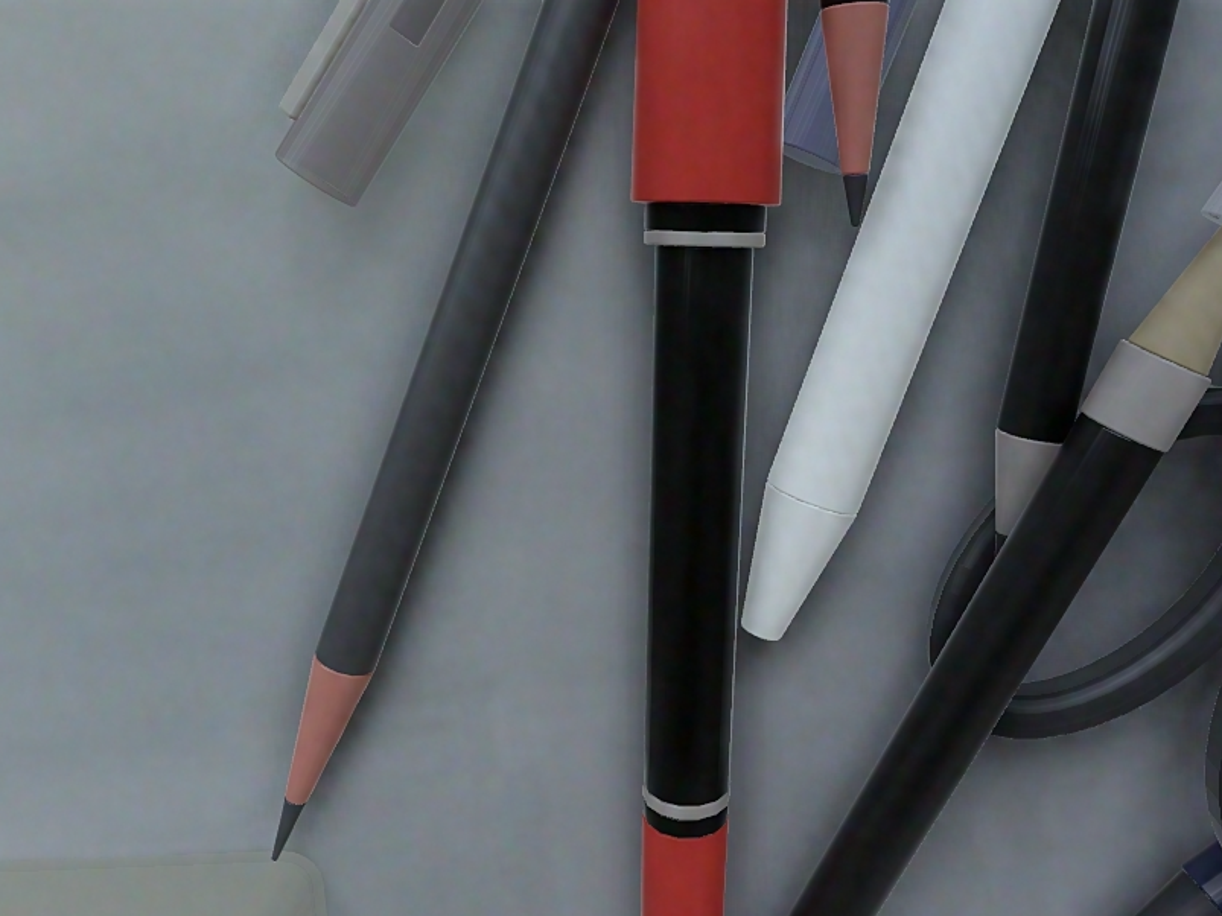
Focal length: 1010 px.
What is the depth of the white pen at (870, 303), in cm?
11.0
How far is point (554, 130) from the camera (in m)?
0.11
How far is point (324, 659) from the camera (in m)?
0.12
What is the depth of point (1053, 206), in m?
0.10
